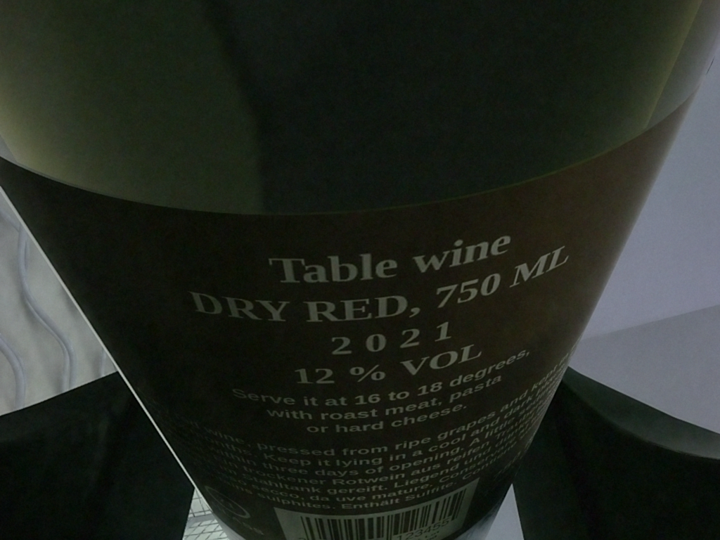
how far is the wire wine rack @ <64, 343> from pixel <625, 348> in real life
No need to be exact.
about 23 in
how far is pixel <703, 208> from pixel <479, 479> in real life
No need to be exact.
about 23 in
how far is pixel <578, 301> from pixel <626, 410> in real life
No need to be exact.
about 2 in
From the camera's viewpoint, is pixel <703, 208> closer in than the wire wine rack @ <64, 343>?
no
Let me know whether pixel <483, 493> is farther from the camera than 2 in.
yes
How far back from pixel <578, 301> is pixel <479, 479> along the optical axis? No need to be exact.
about 1 in
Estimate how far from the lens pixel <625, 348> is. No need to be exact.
about 25 in
